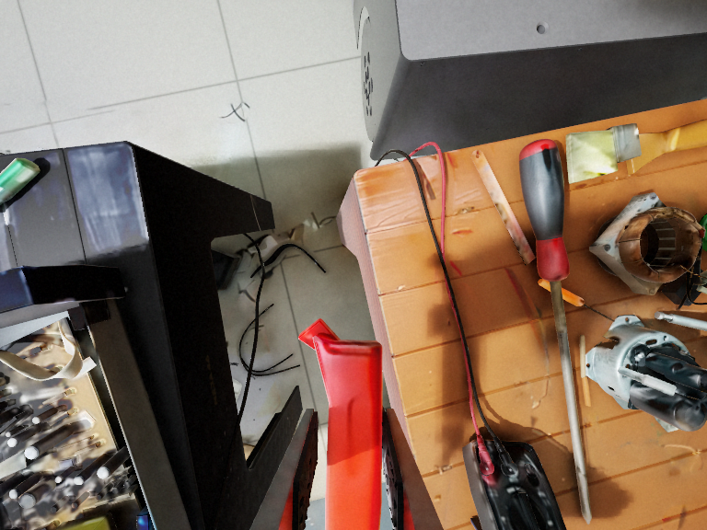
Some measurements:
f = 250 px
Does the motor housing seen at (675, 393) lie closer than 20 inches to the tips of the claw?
Yes.
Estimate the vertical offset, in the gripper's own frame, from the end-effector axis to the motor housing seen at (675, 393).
Down: 0.5 inches.
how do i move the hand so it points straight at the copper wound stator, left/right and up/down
Right: 11.2 inches / up: 3.9 inches.
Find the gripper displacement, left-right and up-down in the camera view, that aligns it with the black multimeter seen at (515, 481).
Right: 5.3 inches / down: 3.6 inches.
